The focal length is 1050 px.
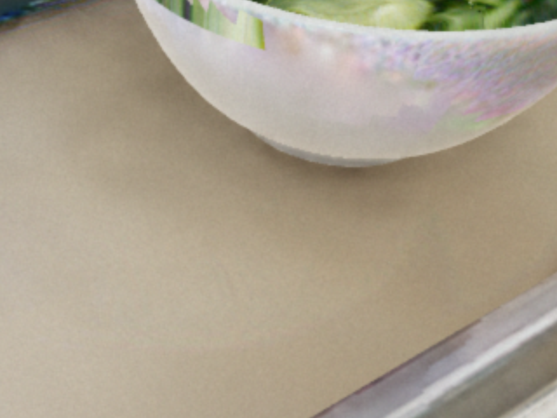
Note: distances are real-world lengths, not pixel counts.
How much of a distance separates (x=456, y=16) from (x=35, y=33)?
0.176 meters

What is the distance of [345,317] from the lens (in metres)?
0.287

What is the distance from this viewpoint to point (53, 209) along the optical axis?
12.00 inches

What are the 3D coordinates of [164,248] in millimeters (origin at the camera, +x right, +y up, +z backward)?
(-33, -11, -299)

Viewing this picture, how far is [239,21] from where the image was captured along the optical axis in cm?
26.4

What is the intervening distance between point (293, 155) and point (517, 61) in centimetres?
8.9

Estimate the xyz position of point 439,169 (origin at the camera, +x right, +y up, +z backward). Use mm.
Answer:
(49, 13, -344)

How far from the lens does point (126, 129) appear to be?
34.0cm

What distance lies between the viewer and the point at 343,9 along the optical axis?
26.5cm

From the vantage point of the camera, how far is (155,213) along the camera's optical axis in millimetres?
310

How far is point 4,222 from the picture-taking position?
29.8cm

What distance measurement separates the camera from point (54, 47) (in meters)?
0.374

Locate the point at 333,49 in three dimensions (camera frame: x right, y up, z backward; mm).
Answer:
(13, 39, -261)

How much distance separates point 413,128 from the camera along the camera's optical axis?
289 millimetres
